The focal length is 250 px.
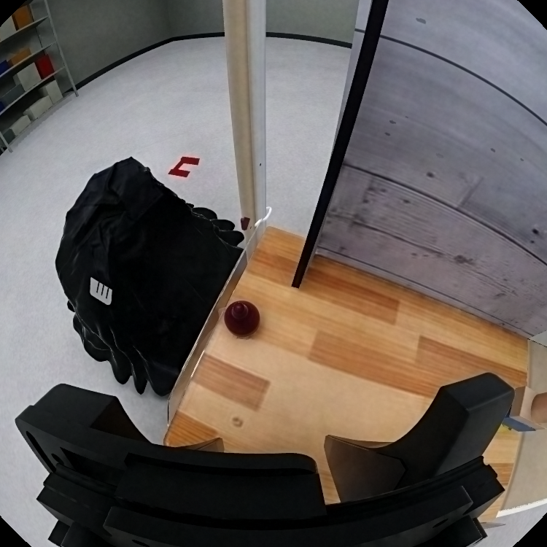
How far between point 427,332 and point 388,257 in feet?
0.299

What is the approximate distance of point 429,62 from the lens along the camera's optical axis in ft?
0.246

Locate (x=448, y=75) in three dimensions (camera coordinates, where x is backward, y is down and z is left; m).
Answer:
(-0.075, -0.098, -0.087)

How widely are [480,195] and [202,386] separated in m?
0.258

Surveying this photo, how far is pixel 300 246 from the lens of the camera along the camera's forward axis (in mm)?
264

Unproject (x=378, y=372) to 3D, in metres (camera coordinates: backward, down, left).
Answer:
(-0.203, 0.090, -0.096)

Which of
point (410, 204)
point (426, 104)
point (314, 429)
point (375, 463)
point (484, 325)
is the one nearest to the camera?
point (375, 463)

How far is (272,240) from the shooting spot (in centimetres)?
26.7

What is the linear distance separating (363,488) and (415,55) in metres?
0.193

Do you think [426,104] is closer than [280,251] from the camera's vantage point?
Yes

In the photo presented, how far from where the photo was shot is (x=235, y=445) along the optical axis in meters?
0.173

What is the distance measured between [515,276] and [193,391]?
1.003ft

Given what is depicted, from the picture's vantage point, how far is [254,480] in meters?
0.027

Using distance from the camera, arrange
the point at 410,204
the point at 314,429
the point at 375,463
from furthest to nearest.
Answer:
the point at 314,429
the point at 410,204
the point at 375,463

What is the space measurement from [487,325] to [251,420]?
0.926 ft

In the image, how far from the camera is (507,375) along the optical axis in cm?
19.0

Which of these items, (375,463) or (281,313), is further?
(281,313)

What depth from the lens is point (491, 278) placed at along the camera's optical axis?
17.2cm

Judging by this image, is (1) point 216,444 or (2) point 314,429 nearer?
(1) point 216,444

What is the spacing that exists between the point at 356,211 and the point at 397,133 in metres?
0.075

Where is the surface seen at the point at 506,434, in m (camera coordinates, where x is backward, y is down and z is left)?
(-0.157, 0.186, -0.268)

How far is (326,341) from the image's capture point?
0.217m

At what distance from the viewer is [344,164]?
15.4 centimetres
